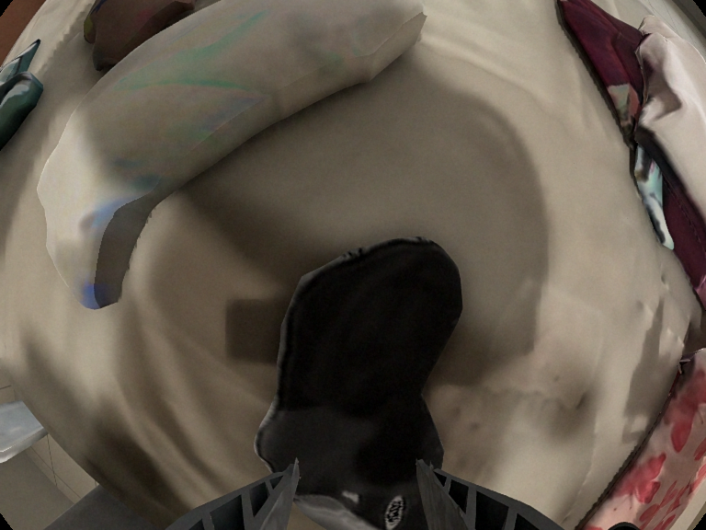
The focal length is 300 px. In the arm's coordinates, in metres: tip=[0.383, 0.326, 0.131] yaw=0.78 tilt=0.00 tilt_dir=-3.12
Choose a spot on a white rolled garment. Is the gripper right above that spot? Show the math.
White rolled garment: pixel (205, 85)
Where the gripper would land: (356, 398)
Error right in the picture ≈ -0.057 m
Error up in the picture ≈ 0.123 m
Picture right, in the arm's axes = (cos(yaw), sin(yaw)) = (cos(0.78), sin(0.78)) = (0.711, 0.703)
Picture up, in the arm's axes = (-sin(yaw), cos(yaw)) = (-0.703, 0.711)
Move = error right × picture right + error up × picture up = -0.057 × (0.711, 0.703) + 0.123 × (-0.703, 0.711) = (-0.127, 0.047) m
Goal = tip + move = (0.383, 0.326) + (-0.127, 0.047) = (0.256, 0.373) m
Distance to move = √((-0.127)² + 0.047²) = 0.135 m
Lined up (within 0.02 m)? 0.135 ≥ 0.02, so no
